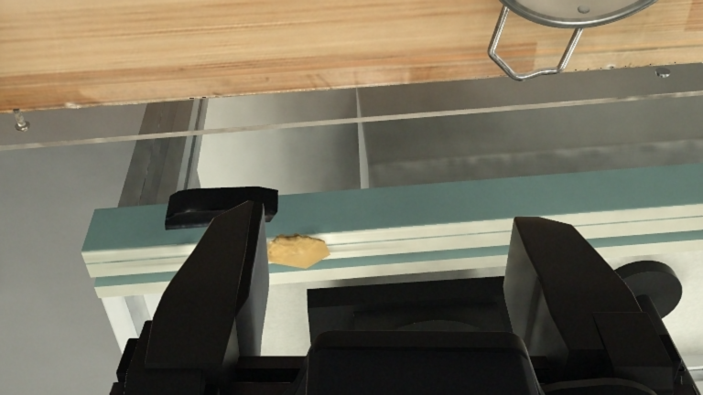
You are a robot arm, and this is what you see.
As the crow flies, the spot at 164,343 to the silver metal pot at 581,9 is 23.7 cm.
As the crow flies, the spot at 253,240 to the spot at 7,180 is 95.1 cm.
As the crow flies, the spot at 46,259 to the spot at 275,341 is 67.4 cm.
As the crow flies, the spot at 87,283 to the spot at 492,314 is 84.1 cm.
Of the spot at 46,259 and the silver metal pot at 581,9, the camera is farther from the spot at 46,259.
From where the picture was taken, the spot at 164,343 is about 12.0 cm away.
